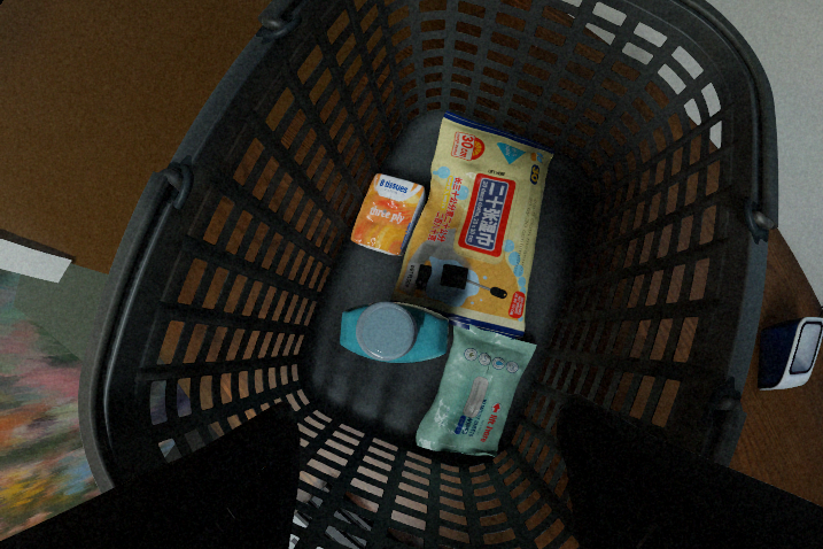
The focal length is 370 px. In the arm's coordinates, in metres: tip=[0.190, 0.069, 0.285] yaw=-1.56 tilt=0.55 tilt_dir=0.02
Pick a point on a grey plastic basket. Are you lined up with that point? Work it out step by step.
Grey plastic basket: pixel (379, 396)
Going straight down, the gripper lands at: (430, 361)
Offset right in the image: about -0.053 m
Offset up in the image: about -0.036 m
Image right, in the arm's axes = (cos(yaw), sin(yaw)) = (cos(-1.56), sin(-1.56)) = (0.011, -1.000)
Image up, in the arm's axes = (-sin(yaw), cos(yaw)) = (1.000, 0.011)
Move = offset right * image right + offset up * image up = -0.053 * (0.011, -1.000) + (-0.036) * (1.000, 0.011) = (-0.037, 0.053) m
New position = tip + move = (0.190, 0.069) + (-0.037, 0.053) = (0.153, 0.122) m
Length of the move = sqrt((-0.037)^2 + 0.053^2) = 0.065 m
Lined up (within 0.02 m)? 0.065 >= 0.02, so no
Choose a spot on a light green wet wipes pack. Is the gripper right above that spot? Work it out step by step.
Light green wet wipes pack: pixel (484, 403)
Going straight down, the gripper lands at: (430, 361)
Offset right in the image: about 0.050 m
Offset up in the image: about -0.039 m
Image right, in the arm's axes = (cos(yaw), sin(yaw)) = (cos(-1.56), sin(-1.56)) = (0.011, -1.000)
Image up, in the arm's axes = (-sin(yaw), cos(yaw)) = (1.000, 0.011)
Move = offset right * image right + offset up * image up = 0.050 * (0.011, -1.000) + (-0.039) * (1.000, 0.011) = (-0.038, -0.050) m
New position = tip + move = (0.190, 0.069) + (-0.038, -0.050) = (0.152, 0.019) m
Length of the move = sqrt((-0.038)^2 + (-0.050)^2) = 0.063 m
Lined up (within 0.02 m)? 0.063 >= 0.02, so no
